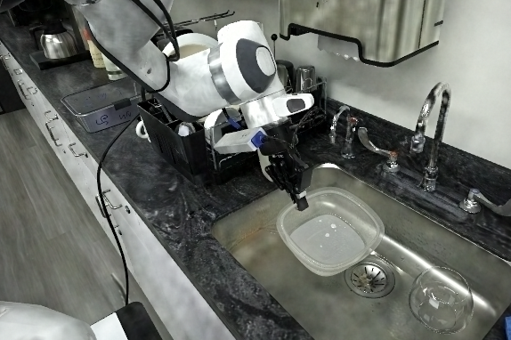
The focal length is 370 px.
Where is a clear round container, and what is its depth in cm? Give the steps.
Pixel: (444, 310)
Edges: (441, 267), (441, 333)
Size in pixels = 333 - 267 = 66 px
True size ≈ 12.9 cm
Distance = focal length * true size / size in pixels = 370 * 12.9 / 66 = 72.3 cm
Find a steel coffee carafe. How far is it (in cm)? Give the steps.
Pixel: (57, 45)
Edges: (45, 20), (61, 57)
Size in pixels = sqrt((61 - 45)^2 + (57 - 20)^2) = 40 px
True size ≈ 19.4 cm
Distance = focal length * true size / size in pixels = 370 * 19.4 / 40 = 179.4 cm
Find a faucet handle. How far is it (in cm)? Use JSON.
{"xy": [502, 210], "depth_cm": 72.6}
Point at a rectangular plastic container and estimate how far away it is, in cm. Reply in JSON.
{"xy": [346, 229], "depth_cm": 74.4}
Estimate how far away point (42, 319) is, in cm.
29.0
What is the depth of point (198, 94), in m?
0.568
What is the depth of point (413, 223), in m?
0.873
